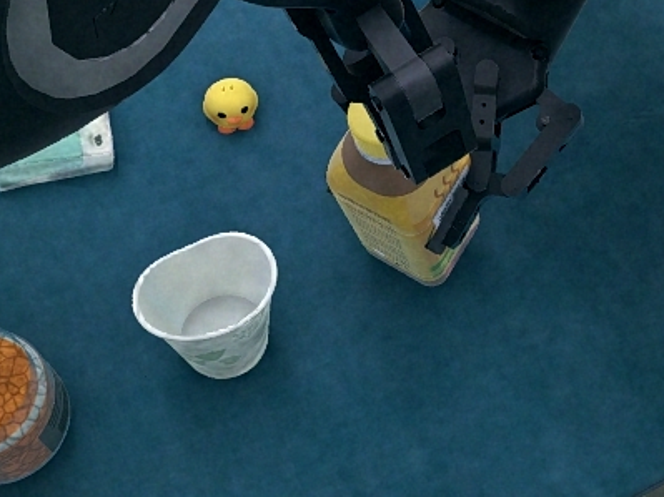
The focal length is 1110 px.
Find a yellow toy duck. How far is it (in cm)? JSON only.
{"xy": [225, 98], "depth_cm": 72.1}
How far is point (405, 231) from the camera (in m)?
0.559
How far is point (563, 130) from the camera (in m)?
0.581
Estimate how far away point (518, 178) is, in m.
0.581
